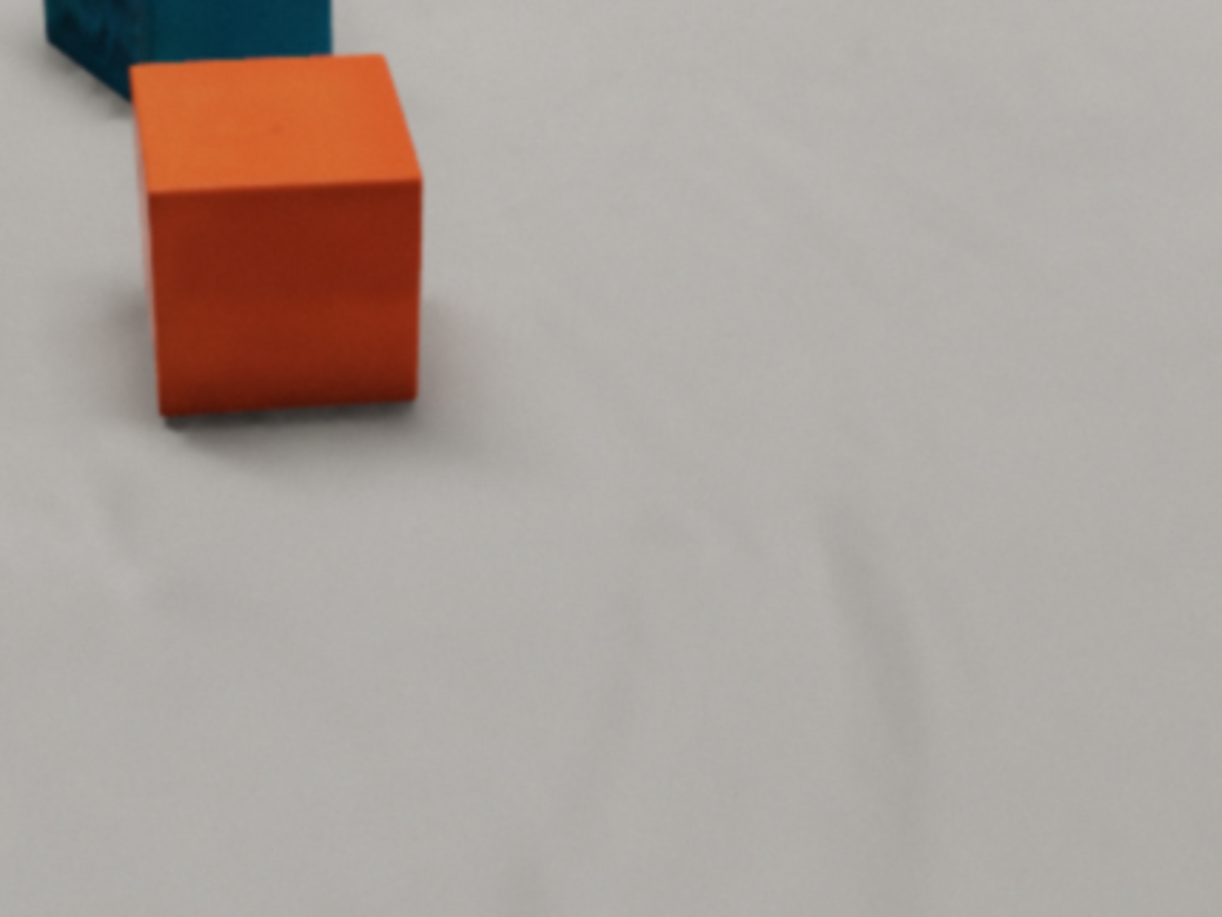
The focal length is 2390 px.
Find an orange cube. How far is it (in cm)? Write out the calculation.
Location: (246, 192)
Opposite edges: (271, 57), (295, 406)
Size in the image = √((295 - 271)² + (406 - 57)²) = 350 px
Actual size ≈ 7.4 cm
Distance = focal length · actual size / size in the image = 2390 · 7.4 / 350 = 50.5 cm
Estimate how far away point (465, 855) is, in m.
0.398
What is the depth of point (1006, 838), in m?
0.408
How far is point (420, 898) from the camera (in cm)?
38.9
